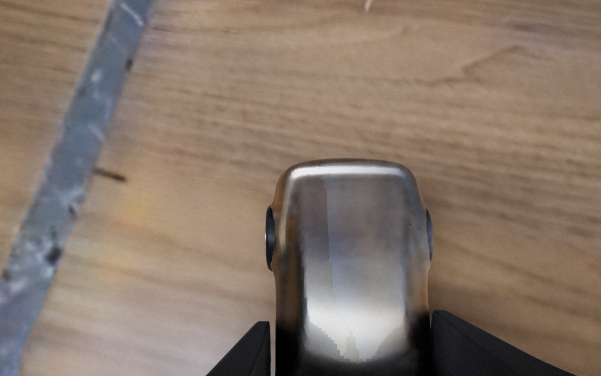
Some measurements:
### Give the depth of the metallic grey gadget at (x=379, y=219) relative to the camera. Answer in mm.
about 97 millimetres

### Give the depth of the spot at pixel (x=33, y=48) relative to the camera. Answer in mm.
about 183 millimetres

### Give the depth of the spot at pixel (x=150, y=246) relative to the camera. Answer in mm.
about 160 millimetres

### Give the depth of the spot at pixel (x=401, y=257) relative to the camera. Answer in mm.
about 93 millimetres

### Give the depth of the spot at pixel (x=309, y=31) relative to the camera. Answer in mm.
about 183 millimetres

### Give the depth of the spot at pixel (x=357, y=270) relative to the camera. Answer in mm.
about 92 millimetres

